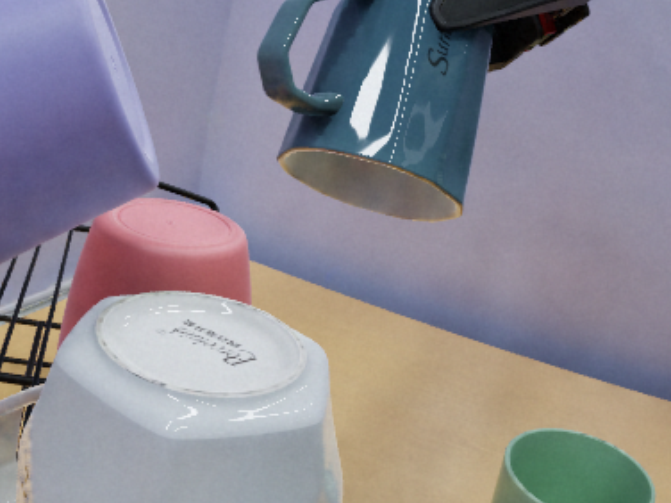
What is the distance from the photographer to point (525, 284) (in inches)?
31.73

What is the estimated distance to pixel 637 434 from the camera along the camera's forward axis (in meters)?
0.652

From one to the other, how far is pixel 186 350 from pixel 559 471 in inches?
12.51

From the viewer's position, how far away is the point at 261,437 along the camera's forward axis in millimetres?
133

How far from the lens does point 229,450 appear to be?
130 mm

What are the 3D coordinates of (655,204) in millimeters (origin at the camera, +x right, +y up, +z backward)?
(353, 44, -727)

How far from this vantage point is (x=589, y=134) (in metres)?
0.735

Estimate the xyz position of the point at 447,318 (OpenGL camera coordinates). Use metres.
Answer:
(0.135, -0.083, -0.853)

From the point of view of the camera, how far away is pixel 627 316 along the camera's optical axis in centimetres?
77.0

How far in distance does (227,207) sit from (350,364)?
1.099ft

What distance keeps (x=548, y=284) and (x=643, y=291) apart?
0.364 ft

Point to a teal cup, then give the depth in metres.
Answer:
(381, 52), 0.278 metres

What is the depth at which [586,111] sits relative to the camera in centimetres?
73.0

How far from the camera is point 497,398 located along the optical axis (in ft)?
2.228
